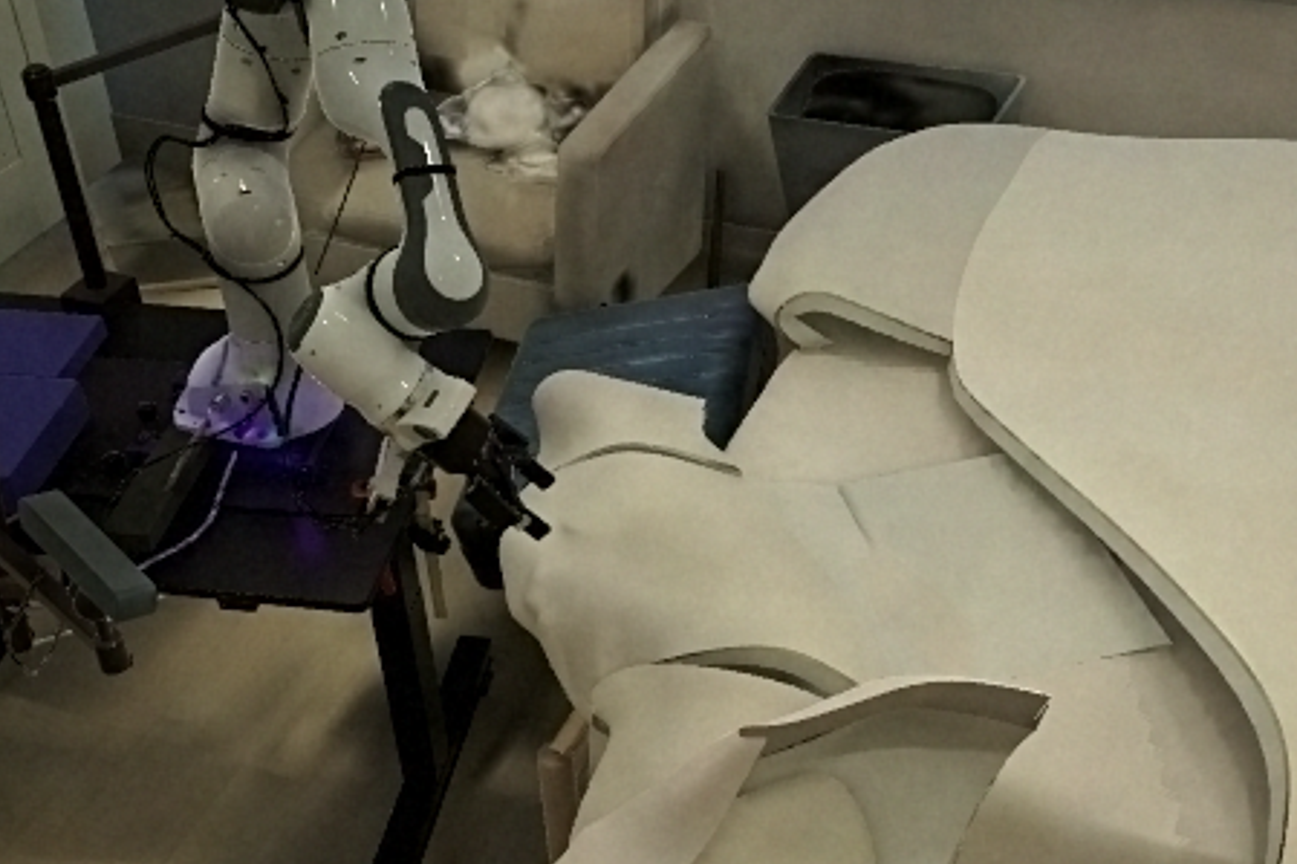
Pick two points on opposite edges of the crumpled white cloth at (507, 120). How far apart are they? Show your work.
True size ≈ 19.2 cm
Opposite edges: (485, 168), (525, 84)
Apparent size = √((525 − 485)² + (168 − 84)²) = 93 px
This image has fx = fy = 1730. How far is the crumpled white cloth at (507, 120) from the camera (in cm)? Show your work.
Distance = focal length × true size / apparent size = 1730 × 19.2 / 93 = 357.2 cm
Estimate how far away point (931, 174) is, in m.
2.943
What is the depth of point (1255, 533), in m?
2.240
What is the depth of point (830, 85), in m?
3.533
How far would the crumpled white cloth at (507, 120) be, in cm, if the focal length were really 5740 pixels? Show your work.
Distance = focal length × true size / apparent size = 5740 × 19.2 / 93 = 1185.0 cm
